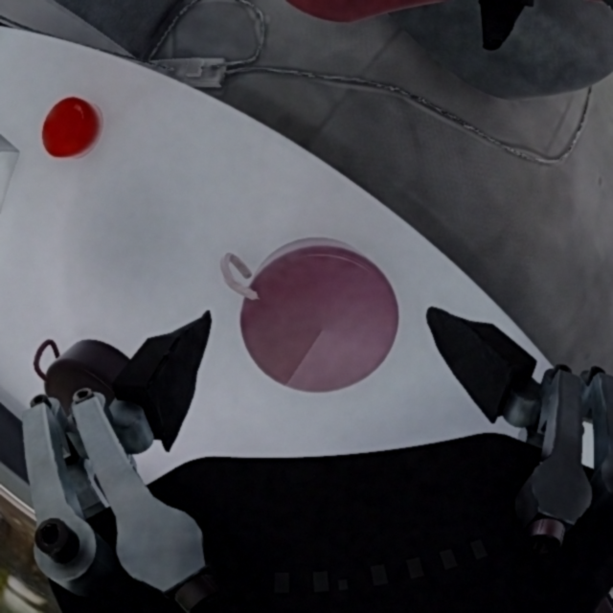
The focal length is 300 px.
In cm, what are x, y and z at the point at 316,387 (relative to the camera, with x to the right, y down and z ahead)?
(0.4, 3.6, 12.9)

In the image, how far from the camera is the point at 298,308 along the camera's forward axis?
0.379ft

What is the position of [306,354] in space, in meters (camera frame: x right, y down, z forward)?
(0.000, 0.020, 0.123)

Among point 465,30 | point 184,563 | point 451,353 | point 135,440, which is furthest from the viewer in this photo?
point 465,30

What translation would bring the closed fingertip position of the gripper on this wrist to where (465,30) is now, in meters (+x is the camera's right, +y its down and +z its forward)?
(0.210, -0.372, 0.105)

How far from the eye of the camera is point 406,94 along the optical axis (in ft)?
1.380

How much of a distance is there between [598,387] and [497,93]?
55.9 centimetres

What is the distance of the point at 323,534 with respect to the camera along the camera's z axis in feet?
0.102

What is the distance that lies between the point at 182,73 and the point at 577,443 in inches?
23.50

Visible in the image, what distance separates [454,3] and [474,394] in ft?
1.495

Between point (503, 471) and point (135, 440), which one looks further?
point (135, 440)

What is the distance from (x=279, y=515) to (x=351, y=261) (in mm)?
91

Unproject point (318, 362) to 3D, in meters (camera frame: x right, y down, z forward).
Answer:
(0.005, 0.023, 0.124)

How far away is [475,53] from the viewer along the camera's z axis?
271 mm

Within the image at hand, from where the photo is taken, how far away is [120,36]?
0.900 feet

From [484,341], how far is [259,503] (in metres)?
0.076

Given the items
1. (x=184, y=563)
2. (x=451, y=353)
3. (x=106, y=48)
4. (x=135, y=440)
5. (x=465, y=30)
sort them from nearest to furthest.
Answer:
(x=184, y=563) < (x=135, y=440) < (x=451, y=353) < (x=465, y=30) < (x=106, y=48)

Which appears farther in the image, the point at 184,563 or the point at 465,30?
the point at 465,30

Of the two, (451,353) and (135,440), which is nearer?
(135,440)

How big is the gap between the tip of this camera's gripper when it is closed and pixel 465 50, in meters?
0.460

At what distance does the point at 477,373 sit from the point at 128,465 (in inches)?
3.64

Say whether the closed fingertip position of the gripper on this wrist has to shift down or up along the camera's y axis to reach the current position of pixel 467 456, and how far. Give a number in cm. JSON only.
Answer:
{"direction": "down", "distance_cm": 2.5}

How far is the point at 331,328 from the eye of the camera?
0.390 feet

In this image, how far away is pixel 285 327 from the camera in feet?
0.387

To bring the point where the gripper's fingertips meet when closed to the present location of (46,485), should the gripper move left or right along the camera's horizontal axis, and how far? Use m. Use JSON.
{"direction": "left", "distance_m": 0.042}

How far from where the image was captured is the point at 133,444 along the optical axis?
2.33 inches

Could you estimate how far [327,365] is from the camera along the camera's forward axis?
12.5cm
